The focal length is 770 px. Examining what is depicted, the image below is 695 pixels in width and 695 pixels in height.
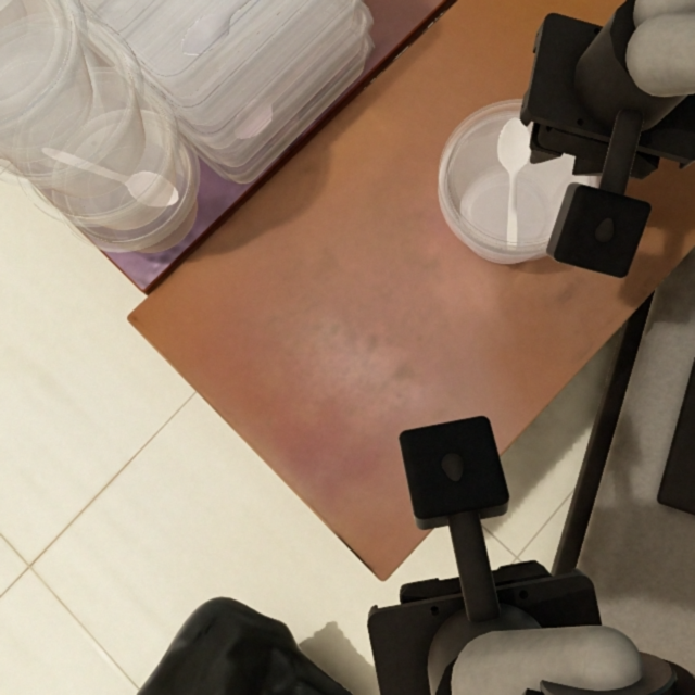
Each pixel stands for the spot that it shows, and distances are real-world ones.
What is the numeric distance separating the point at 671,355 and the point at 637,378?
3.8cm

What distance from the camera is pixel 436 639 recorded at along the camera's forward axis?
339 mm

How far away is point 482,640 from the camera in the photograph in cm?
29.0

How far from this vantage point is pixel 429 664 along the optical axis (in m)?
0.334

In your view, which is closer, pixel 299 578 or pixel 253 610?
pixel 253 610

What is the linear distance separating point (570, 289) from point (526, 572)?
13.10 inches

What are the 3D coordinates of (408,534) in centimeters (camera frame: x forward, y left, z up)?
(60.6, -4.8, -14.7)

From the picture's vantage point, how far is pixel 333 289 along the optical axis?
25.72 inches

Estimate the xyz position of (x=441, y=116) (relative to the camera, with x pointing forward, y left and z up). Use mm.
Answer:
(679, -82, 202)

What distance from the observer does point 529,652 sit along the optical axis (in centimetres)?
26.0

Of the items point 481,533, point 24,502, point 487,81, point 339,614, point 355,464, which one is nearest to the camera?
point 481,533

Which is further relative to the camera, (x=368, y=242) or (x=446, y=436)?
(x=368, y=242)

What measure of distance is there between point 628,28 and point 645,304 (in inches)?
18.37

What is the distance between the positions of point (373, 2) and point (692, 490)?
51.9 cm

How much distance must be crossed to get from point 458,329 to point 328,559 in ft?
1.207

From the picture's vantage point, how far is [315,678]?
30.30 inches

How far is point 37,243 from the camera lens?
3.247ft

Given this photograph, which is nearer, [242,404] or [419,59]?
[242,404]

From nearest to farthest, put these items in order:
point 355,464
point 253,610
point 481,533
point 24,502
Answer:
1. point 481,533
2. point 355,464
3. point 253,610
4. point 24,502

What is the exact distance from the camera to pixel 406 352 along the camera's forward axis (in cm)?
63.7

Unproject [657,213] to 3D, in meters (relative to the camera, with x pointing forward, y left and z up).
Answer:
(0.644, -0.258, 0.112)

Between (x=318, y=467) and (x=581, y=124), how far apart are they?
1.085ft

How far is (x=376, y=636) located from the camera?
0.346 m
